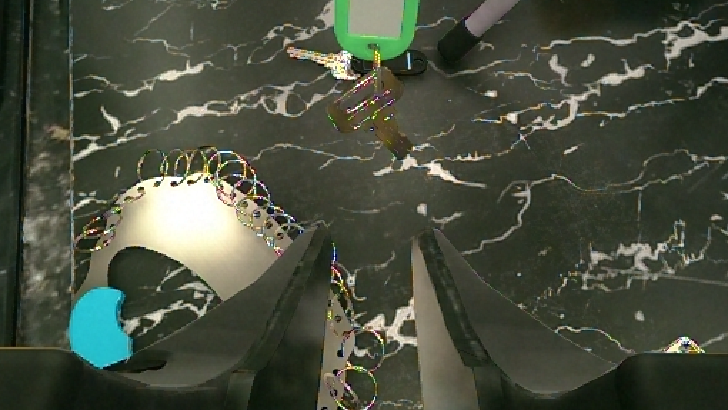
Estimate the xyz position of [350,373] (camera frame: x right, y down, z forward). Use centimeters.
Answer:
(-0.7, 8.4, 33.7)

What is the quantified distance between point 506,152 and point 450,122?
38 millimetres

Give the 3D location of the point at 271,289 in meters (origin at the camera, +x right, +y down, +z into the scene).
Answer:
(-0.014, 0.013, 0.105)

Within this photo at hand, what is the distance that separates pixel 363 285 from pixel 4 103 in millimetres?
261

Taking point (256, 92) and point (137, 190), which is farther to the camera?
point (256, 92)

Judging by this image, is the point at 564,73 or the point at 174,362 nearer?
the point at 174,362

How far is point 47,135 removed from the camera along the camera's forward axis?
0.436 metres

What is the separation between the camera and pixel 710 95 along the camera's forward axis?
0.404 meters

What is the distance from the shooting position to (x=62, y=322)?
1.237 feet

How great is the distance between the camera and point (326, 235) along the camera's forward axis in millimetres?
140

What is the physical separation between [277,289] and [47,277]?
1.093 ft

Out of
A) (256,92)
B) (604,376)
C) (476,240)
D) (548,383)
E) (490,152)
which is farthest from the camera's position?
(256,92)

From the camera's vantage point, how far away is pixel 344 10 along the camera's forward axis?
172mm

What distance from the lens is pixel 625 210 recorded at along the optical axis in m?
0.371

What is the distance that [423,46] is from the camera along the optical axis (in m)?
0.430

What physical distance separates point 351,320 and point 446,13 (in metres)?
0.219

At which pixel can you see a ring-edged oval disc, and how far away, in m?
(194, 215), 0.375 m

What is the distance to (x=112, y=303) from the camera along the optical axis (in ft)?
1.152
